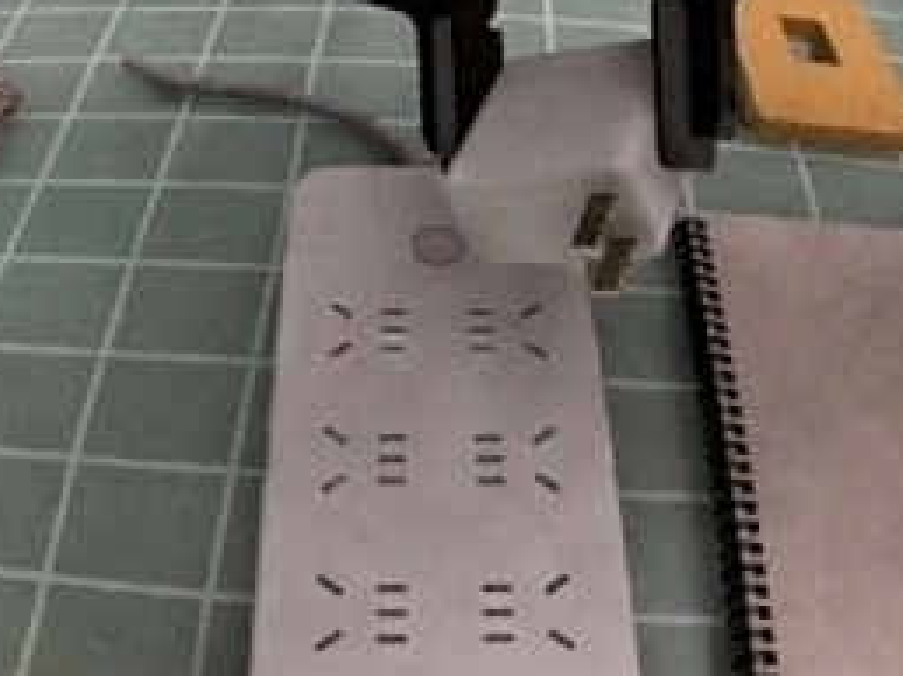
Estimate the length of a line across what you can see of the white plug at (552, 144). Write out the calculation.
Physical size ≈ 4.8 cm
Opposite edges: (476, 121), (682, 185)
Size in the image = √((682 − 476)² + (185 − 121)²) = 216 px
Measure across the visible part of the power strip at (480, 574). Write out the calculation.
Physical size ≈ 8.8 cm
Opposite edges: (255, 574), (625, 574)
Size in the image = 625 − 255 = 370 px
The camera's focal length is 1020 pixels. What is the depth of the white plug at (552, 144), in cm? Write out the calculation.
Distance = focal length × physical size / size in the image = 1020 × 4.8 / 216 = 22.7 cm
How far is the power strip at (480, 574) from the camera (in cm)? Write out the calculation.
Distance = focal length × physical size / size in the image = 1020 × 8.8 / 370 = 24.3 cm
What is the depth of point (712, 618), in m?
0.259
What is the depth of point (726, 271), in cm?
32.0
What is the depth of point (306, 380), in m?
0.272
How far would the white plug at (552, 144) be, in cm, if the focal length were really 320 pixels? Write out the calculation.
Distance = focal length × physical size / size in the image = 320 × 4.8 / 216 = 7.1 cm
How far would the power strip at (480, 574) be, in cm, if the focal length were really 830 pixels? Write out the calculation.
Distance = focal length × physical size / size in the image = 830 × 8.8 / 370 = 19.7 cm
